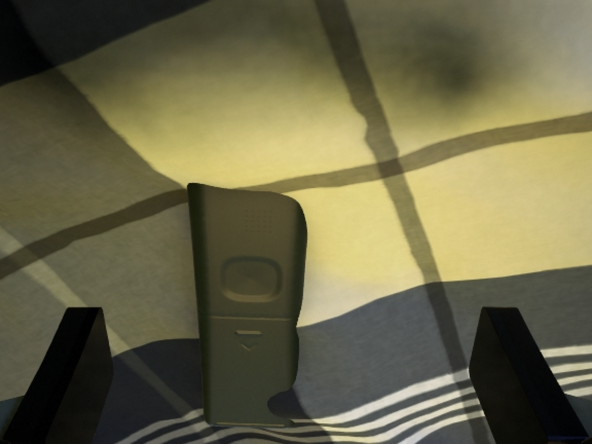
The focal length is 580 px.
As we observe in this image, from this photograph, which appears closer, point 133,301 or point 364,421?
point 133,301

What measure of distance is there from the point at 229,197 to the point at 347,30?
0.082m

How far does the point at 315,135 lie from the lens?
188mm

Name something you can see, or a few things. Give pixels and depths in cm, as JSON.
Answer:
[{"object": "remote", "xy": [263, 354], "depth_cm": 26.6}]

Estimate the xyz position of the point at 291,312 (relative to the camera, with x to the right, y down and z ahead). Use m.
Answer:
(-0.002, 0.040, 0.251)

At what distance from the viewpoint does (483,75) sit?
17.0cm

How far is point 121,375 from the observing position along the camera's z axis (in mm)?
291

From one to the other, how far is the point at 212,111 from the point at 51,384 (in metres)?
0.097

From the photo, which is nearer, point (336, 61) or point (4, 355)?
point (336, 61)

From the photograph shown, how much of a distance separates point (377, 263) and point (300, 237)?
0.037 meters

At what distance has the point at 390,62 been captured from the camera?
0.165 meters

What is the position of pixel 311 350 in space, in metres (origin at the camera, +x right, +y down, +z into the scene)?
(0.007, 0.060, 0.269)

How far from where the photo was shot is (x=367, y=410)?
289 millimetres

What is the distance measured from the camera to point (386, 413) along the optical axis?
0.955 ft

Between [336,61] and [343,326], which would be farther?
[343,326]

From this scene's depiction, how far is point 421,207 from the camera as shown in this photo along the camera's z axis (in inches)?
8.52

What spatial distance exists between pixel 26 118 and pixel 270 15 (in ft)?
0.283

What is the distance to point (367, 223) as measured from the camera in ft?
0.736
